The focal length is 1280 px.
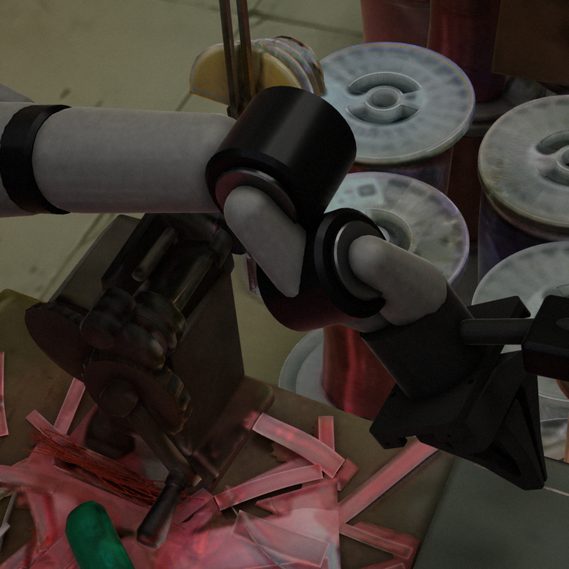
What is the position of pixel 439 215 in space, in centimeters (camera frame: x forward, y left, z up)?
(129.7, -15.7, 7.0)

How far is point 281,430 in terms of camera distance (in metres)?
0.874

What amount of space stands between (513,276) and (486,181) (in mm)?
141

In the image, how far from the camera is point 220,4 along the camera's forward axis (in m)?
0.805

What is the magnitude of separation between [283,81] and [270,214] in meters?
0.229

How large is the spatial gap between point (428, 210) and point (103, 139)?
0.654m

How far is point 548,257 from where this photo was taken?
1.240 m

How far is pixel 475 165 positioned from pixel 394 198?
0.511m

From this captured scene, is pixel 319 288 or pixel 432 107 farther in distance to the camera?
pixel 432 107

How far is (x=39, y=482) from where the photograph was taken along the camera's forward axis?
2.840 feet

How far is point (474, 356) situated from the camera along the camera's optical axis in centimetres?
70.3

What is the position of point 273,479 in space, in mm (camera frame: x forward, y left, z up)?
(851, 7, -129)

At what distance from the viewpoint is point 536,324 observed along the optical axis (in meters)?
0.663

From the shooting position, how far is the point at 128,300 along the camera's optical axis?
762 mm

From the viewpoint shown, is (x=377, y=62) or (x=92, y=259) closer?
(x=92, y=259)

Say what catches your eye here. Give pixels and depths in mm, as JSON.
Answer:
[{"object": "green rod", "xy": [93, 553], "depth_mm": 800}]

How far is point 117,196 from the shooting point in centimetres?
70.1

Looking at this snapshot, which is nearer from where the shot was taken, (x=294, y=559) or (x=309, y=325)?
(x=309, y=325)
